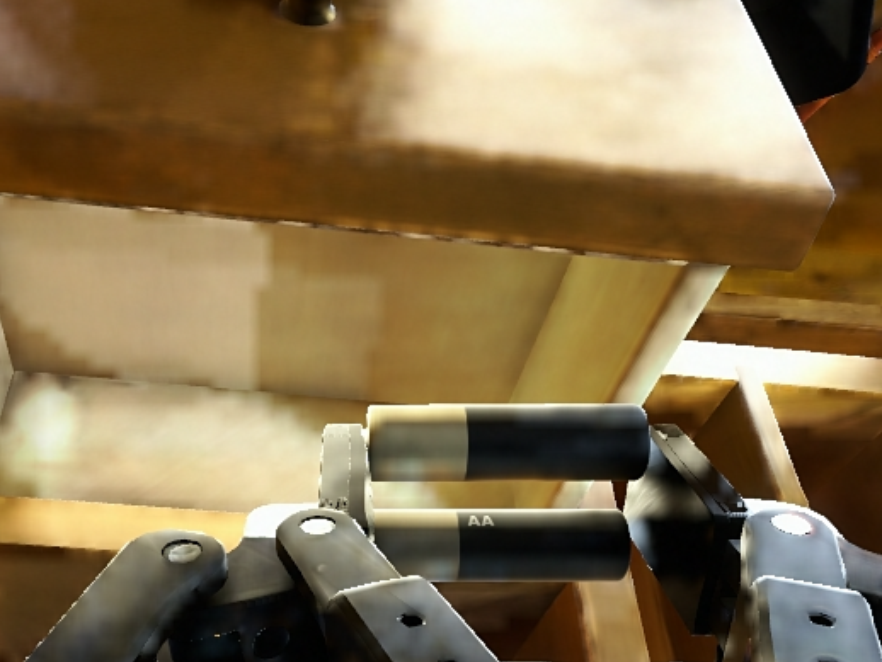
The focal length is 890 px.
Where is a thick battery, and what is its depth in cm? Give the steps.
Pixel: (400, 531)
Opposite edges: (502, 508), (502, 582)
Apparent size = 582 - 508 = 74 px
Physical size ≈ 1.4 cm
Depth = focal length × physical size / apparent size = 890 × 1.4 / 74 = 16.8 cm
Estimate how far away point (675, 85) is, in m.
0.184
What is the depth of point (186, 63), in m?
0.168
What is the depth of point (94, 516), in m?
0.265
